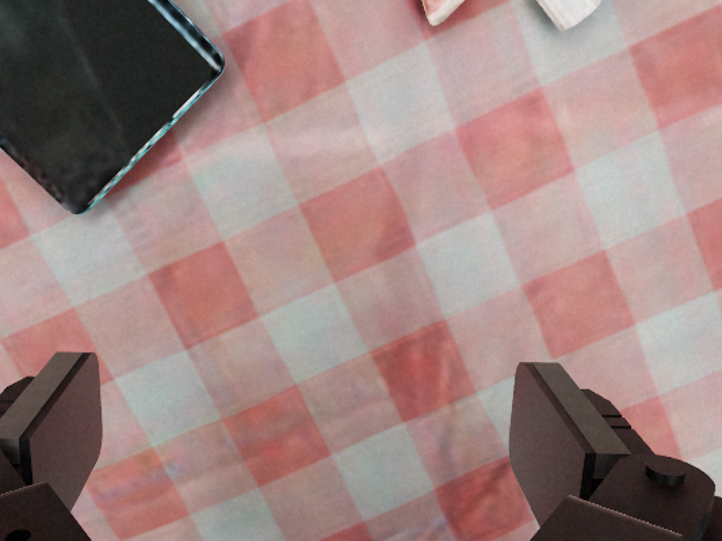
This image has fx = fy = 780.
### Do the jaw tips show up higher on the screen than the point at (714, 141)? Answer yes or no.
no

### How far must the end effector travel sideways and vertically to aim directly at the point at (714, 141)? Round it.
right 14 cm, then up 4 cm

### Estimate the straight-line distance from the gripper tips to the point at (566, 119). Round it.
16 cm

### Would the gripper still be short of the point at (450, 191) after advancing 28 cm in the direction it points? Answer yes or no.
no

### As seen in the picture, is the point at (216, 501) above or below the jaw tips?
below

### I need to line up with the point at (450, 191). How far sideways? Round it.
right 5 cm

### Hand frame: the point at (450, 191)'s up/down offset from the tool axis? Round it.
up 2 cm

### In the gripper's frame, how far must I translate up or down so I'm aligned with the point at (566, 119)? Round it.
up 4 cm

